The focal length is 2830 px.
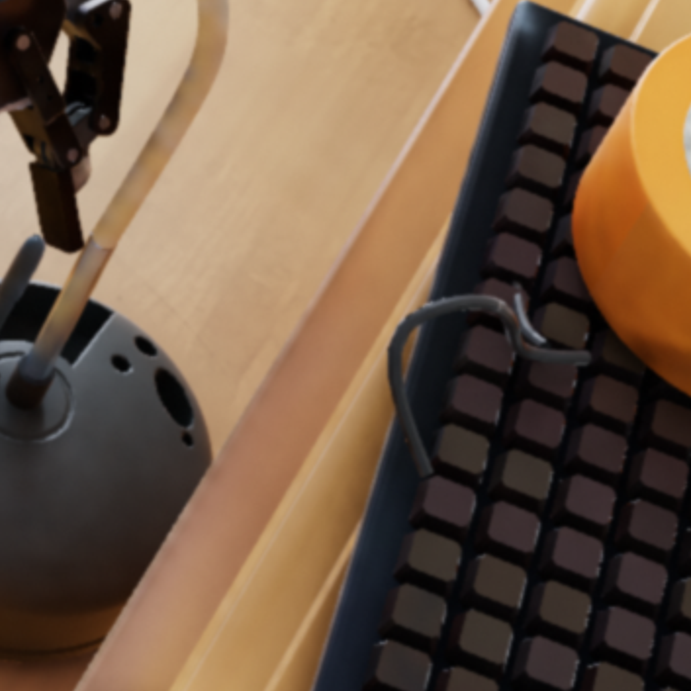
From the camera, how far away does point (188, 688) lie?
2.486ft

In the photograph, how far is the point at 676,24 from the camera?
959 mm

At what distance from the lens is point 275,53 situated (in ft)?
4.839

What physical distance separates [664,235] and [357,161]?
65.6 cm

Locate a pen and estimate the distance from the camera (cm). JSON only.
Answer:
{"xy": [24, 267], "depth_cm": 115.6}

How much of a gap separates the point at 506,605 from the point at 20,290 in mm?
447

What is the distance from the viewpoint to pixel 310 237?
1.418 m

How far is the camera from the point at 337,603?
77.5 cm

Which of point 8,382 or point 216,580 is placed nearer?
point 216,580

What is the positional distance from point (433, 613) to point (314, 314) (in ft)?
0.529

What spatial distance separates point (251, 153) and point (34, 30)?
31.3 centimetres

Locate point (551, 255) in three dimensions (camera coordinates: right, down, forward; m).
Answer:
(0.062, -0.027, 0.863)

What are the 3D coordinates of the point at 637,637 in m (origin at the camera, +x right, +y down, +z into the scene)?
(0.080, 0.080, 0.784)

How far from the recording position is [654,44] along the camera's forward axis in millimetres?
950

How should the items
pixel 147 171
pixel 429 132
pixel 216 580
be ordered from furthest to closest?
1. pixel 147 171
2. pixel 429 132
3. pixel 216 580

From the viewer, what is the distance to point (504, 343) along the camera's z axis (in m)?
0.829

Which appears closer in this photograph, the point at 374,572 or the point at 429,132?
the point at 374,572

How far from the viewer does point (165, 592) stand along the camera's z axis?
0.825 metres
